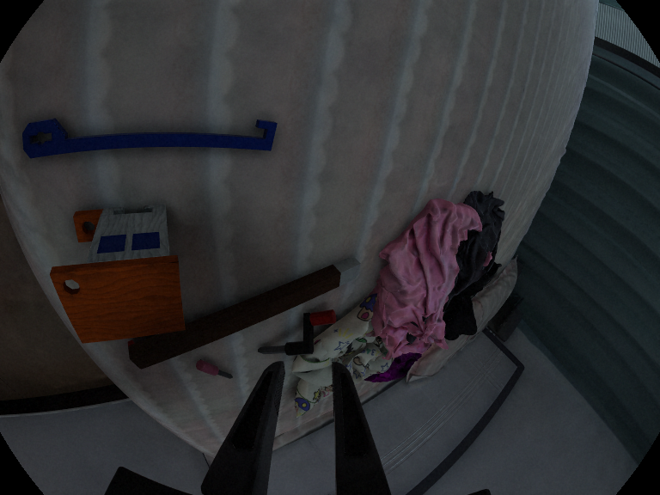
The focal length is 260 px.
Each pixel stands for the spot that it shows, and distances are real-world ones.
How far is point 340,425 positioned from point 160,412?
1.271 ft

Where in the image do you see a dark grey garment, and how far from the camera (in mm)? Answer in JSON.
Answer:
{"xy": [485, 242], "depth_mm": 402}

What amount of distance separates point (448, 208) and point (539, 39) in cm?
39.6

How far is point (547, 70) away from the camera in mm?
316

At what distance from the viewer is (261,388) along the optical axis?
0.336 ft

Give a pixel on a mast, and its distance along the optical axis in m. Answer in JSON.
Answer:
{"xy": [138, 351], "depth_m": 0.181}

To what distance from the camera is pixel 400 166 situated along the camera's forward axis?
25.4 cm

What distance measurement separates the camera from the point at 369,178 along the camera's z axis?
0.794ft

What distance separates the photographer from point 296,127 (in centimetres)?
17.3

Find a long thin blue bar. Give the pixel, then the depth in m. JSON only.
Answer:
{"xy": [244, 142], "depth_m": 0.152}

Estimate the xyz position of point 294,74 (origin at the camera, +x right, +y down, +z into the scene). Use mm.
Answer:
(-24, -116, 146)

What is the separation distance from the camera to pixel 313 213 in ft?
0.760

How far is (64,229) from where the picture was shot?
0.112 m

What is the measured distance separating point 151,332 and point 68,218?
0.099 m

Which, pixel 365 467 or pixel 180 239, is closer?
pixel 365 467

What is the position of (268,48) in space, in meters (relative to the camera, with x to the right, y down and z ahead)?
(-0.038, -0.124, 0.126)

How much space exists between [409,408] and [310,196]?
984mm

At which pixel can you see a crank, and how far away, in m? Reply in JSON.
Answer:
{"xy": [297, 345], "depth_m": 0.291}

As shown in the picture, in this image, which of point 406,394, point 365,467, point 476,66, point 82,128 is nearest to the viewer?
point 365,467

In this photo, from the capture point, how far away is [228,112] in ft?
0.460

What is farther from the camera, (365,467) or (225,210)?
(225,210)
